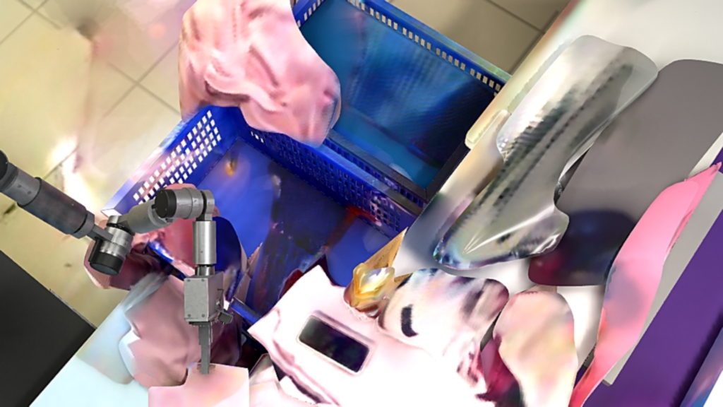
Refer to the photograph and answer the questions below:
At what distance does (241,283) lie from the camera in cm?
193.2

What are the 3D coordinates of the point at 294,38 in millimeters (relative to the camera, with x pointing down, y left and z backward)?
(-422, 171, -2021)

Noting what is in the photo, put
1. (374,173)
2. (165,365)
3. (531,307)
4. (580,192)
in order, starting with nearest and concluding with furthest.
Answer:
(531,307)
(580,192)
(165,365)
(374,173)

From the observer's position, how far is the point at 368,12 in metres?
2.217

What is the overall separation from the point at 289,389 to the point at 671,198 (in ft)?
2.980

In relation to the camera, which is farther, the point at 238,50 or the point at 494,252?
the point at 238,50

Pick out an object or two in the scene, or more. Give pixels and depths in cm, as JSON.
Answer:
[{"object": "dark grey cloth", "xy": [666, 136], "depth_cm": 177.4}, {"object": "black phone", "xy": [350, 354], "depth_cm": 163.4}, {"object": "pink cloth", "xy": [298, 87], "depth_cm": 199.0}, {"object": "grey bag", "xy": [527, 184], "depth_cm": 172.5}]

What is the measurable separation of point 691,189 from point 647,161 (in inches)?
4.50

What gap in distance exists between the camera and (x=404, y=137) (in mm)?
2049

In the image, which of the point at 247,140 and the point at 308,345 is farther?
the point at 247,140

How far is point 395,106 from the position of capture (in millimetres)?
2084

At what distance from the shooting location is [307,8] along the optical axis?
2.181 meters

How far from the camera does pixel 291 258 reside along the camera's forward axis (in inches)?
86.58

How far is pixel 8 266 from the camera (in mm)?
2171

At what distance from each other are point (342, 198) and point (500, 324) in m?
0.707

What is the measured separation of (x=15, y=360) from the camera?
2.073m

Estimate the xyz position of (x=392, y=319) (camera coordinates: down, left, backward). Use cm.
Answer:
(24.0, -6.5, -163.2)

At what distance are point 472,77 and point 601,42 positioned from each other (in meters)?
0.360
